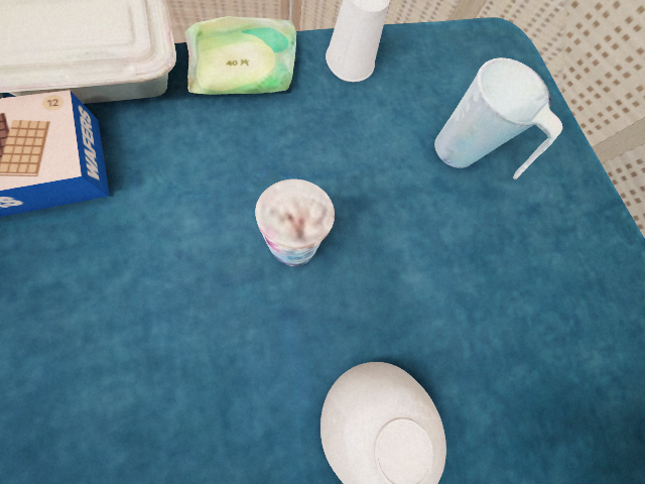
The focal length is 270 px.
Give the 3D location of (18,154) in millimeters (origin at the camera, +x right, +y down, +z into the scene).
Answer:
(-276, -79, 250)

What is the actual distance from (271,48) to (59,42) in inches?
8.27

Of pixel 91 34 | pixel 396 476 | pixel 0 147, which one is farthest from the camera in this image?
pixel 91 34

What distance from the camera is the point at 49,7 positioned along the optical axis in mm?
279

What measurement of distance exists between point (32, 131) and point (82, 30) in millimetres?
116

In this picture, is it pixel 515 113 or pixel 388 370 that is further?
pixel 515 113

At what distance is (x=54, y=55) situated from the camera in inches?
10.41

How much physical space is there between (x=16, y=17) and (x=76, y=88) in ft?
0.261

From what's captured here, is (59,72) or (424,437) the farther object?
(59,72)

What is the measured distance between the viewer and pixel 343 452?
8.89 inches

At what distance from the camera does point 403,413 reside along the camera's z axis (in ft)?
0.744

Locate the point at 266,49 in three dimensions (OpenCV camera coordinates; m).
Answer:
(-0.067, -0.231, 0.330)

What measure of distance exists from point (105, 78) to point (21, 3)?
116mm

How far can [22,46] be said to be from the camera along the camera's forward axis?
0.264m

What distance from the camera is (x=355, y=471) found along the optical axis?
0.218 meters

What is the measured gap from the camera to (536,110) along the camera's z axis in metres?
0.293

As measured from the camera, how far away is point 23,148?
0.252 metres
